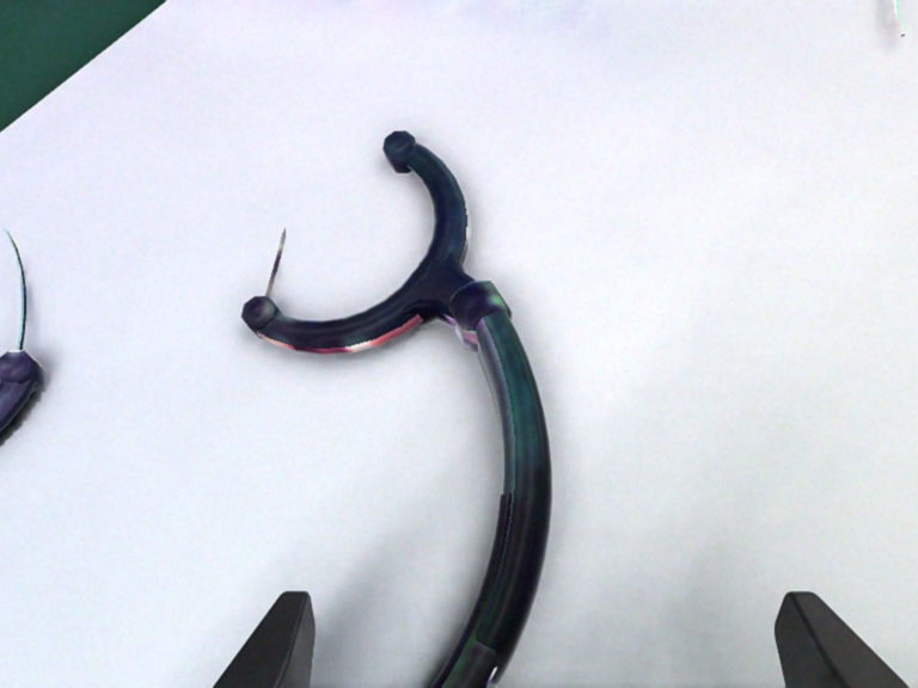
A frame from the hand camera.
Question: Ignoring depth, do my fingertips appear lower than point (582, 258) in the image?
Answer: Yes.

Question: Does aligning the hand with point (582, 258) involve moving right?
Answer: yes

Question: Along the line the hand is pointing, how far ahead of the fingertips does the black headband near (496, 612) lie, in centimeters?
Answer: 2.5 centimeters ahead.

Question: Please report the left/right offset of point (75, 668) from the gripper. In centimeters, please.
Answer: Should be 10.7 centimeters to the left.

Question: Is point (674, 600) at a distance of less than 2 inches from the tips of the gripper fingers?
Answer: no

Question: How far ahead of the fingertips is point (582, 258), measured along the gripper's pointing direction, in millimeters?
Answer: Something like 121 millimeters.

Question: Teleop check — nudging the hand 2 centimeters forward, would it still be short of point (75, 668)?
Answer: yes

